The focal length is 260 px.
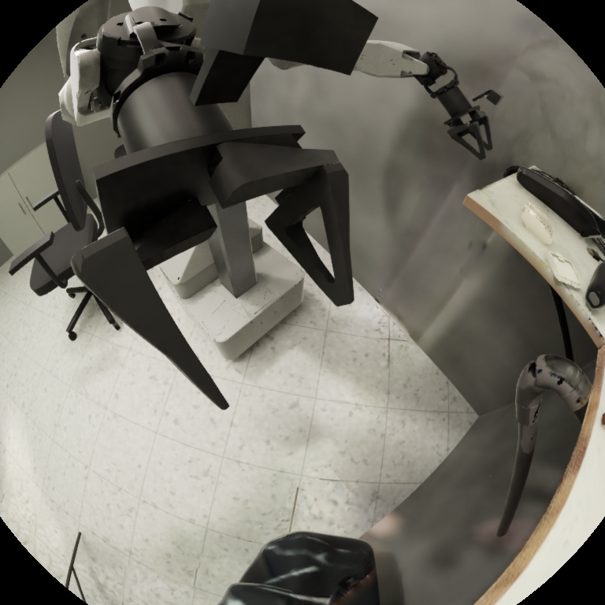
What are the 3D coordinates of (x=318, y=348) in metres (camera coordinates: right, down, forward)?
(0.076, 0.218, 1.194)

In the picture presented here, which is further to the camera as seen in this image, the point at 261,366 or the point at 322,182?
the point at 261,366

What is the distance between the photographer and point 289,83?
1.00m

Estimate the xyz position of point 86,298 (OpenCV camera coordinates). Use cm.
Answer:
(-129.4, -2.1, 114.4)

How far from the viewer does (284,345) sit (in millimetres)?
1196

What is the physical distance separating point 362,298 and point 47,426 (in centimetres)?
199.4

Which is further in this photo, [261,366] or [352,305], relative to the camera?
[352,305]

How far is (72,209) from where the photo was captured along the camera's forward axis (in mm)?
685

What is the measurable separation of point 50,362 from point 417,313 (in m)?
2.15

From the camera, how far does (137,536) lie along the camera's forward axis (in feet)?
2.00

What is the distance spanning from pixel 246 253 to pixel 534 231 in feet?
2.83

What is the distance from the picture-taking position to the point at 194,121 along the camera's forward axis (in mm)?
84

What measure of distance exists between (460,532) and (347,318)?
106.8 centimetres

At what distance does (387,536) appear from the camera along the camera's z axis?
59.0 cm

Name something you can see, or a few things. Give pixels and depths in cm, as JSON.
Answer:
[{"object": "black clipper", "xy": [548, 192], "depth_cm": 23.3}, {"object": "white hair accessory", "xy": [535, 215], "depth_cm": 20.1}]

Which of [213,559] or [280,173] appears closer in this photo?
[280,173]

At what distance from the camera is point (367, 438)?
961 millimetres

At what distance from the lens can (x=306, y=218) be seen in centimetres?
156.8
